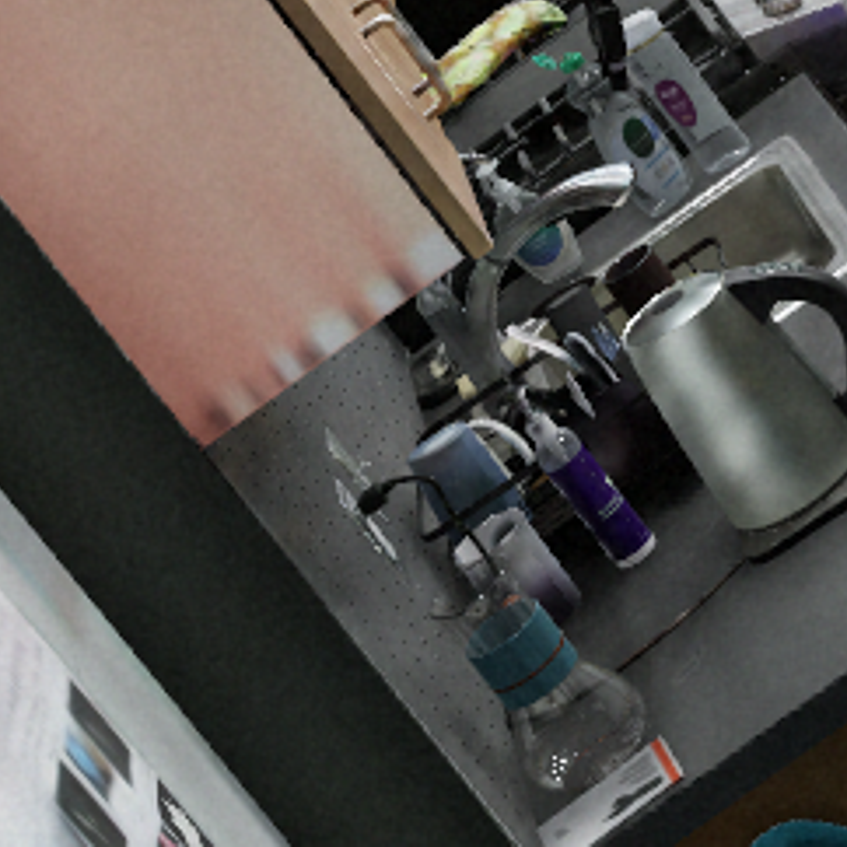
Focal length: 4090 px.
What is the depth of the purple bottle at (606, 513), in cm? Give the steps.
Physical span: about 15.7 cm
Edges: (549, 439), (642, 559)
Apparent span = sqrt((642 - 549)^2 + (559 - 439)^2) = 152 px
Distance = focal length * physical span / apparent span = 4090 * 15.7 / 152 = 422.5 cm
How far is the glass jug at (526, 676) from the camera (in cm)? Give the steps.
Physical span: about 22.8 cm
Edges: (441, 591), (619, 769)
Apparent span = sqrt((619 - 441)^2 + (769 - 591)^2) = 252 px
Distance = focal length * physical span / apparent span = 4090 * 22.8 / 252 = 370.0 cm
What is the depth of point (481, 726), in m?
3.803
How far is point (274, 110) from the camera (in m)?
3.397
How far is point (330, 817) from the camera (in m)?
3.545
